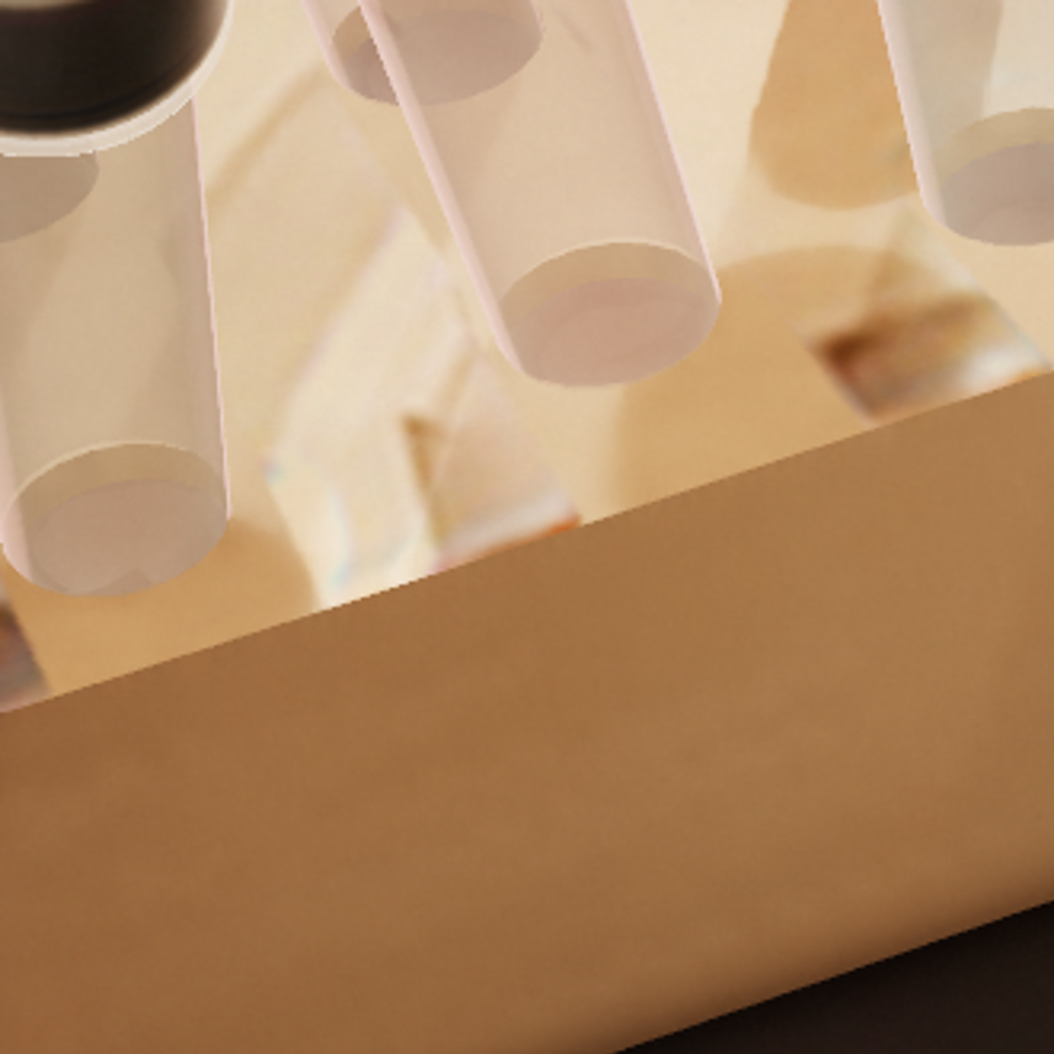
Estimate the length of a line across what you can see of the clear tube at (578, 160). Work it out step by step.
Real size ≈ 2.2 cm
Edge pixels: (444, 214), (666, 125)
Size in the image = √((666 − 444)² + (214 − 125)²) = 239 px
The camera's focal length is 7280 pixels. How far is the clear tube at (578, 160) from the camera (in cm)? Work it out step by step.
Distance = focal length × real size ÷ size in the image = 7280 × 2.2 ÷ 239 = 67.0 cm
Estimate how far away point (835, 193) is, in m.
0.709
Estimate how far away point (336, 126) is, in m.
0.723
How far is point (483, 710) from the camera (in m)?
0.687
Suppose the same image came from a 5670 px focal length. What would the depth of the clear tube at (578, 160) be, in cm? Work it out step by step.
Distance = focal length × real size ÷ size in the image = 5670 × 2.2 ÷ 239 = 52.2 cm
